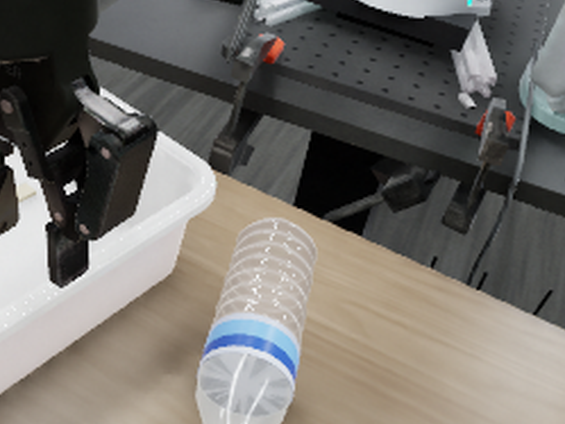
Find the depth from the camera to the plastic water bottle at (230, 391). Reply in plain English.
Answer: The depth at the plastic water bottle at (230, 391) is 18.1in.
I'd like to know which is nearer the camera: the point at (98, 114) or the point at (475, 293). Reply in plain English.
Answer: Of the point at (98, 114) and the point at (475, 293), the camera is closer to the point at (98, 114).
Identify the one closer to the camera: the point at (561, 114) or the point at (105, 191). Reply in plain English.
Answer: Depth-wise, of the point at (561, 114) and the point at (105, 191), the nearer is the point at (105, 191).
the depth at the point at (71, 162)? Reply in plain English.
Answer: The point at (71, 162) is at a depth of 13.0in.
